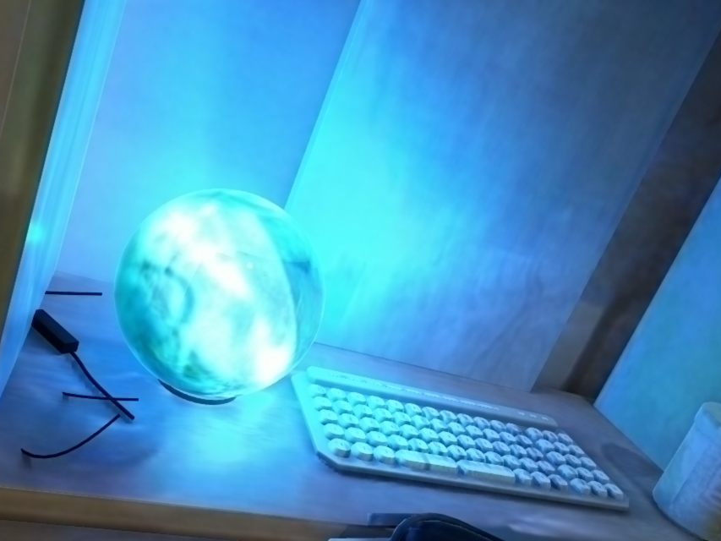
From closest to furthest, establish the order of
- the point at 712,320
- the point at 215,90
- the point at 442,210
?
the point at 215,90
the point at 442,210
the point at 712,320

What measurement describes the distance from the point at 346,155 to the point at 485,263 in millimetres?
176

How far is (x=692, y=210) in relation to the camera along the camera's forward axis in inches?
28.03

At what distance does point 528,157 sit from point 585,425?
0.942 ft

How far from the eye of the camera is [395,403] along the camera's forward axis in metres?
0.502

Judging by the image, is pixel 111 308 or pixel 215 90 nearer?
pixel 111 308

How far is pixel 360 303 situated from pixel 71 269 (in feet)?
0.853

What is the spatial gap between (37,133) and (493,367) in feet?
1.656

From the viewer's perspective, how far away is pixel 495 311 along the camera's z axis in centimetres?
61.7

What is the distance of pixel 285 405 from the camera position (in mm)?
452

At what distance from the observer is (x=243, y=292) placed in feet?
1.205

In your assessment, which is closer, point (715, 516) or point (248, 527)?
point (248, 527)

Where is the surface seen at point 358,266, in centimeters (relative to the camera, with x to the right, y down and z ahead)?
(-0.2, -0.3, 55.7)

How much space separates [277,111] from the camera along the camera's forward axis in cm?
54.3

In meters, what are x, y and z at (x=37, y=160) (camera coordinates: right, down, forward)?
(-0.129, -0.044, 0.244)

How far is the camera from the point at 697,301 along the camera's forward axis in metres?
0.627

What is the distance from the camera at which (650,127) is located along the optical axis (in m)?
0.586

